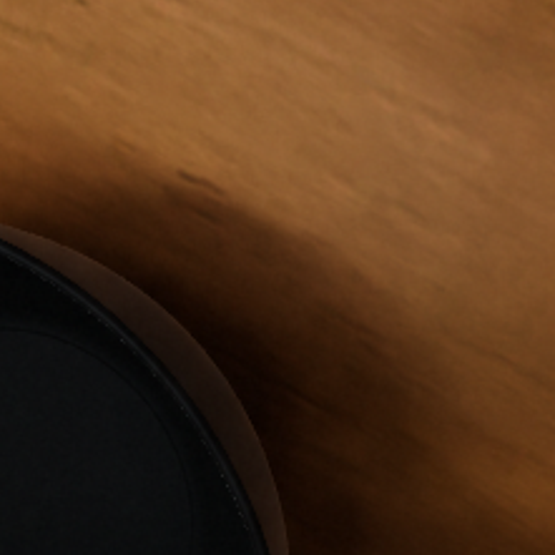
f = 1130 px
Q: Give me the direct distance from the point at x=488, y=21 to the point at x=428, y=139. [centimeters]
A: 2.7
Q: What's the distance to the point at x=488, y=21 from the camera position, in centimeters?
A: 23.0
Q: What is the distance between the camera and the point at x=174, y=506, in centimeters?
A: 27.0
Q: What's the distance from my viewpoint to the point at x=330, y=272, in centimeters?
A: 25.0
Q: What's the depth of the point at x=508, y=483 in this frame, in centimeters?
A: 24.9
Q: How far does the camera sit from the point at x=428, y=139, in centimeters?
A: 23.8
Q: What distance separates the point at x=448, y=149 from the camera, in centimeters?
A: 23.8
